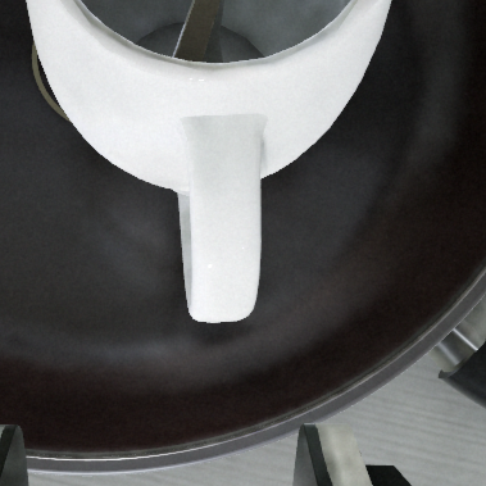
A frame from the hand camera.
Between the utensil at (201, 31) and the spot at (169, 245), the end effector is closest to the utensil at (201, 31).
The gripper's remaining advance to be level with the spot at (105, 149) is 12.1 cm.
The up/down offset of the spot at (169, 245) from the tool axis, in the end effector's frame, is 4.2 cm down.
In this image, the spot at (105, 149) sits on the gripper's left.
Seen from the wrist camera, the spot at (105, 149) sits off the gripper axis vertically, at 1.0 cm up.
